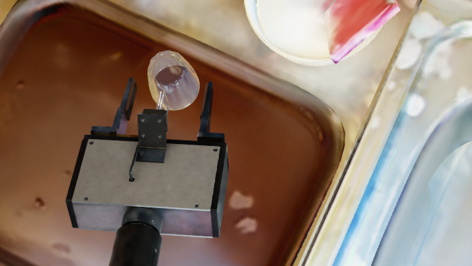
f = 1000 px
Tell me the width of the clear glass cup at pixel [168, 69] in the real world. Answer: 53 millimeters or so.
Looking at this photo, what's the depth of the clear glass cup at pixel [168, 69]? Answer: It's 1036 millimeters away.
